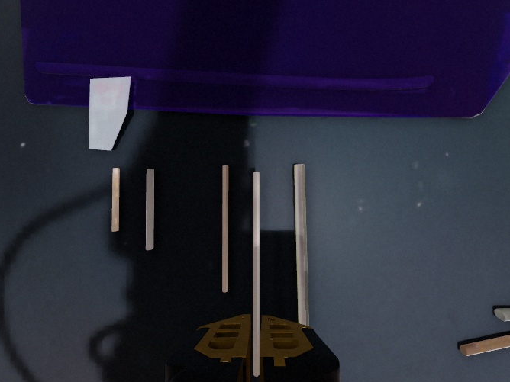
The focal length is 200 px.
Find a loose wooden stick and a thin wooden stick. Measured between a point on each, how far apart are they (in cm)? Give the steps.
Loose wooden stick: pixel (303, 302), depth ≈ 13.7 cm
Thin wooden stick: pixel (256, 321), depth ≈ 12.0 cm
Offset across the image ≈ 3.2 cm
Depth offset = 13.7 - 12.0 = 1.7 cm
Total distance = sqrt(offset across the image^2 + depth offset^2) = sqrt(3.2^2 + 1.7^2) = 3.6 cm
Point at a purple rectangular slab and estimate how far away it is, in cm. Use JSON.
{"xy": [453, 33], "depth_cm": 14.2}
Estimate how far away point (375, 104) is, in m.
0.14
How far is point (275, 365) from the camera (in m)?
0.07
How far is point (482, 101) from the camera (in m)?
0.14
